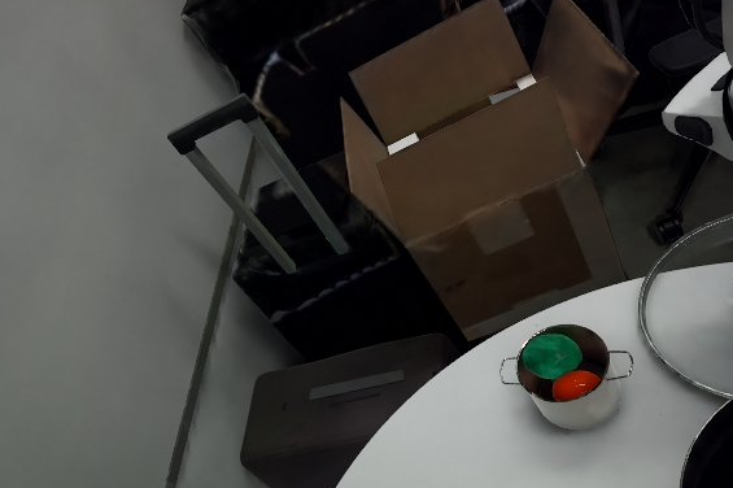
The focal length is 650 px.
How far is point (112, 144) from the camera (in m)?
1.32
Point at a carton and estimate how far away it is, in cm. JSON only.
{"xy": [491, 248], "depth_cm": 95.4}
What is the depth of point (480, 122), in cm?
85.8
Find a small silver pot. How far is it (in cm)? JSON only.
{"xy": [594, 413], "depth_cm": 66.0}
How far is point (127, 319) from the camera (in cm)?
121.8
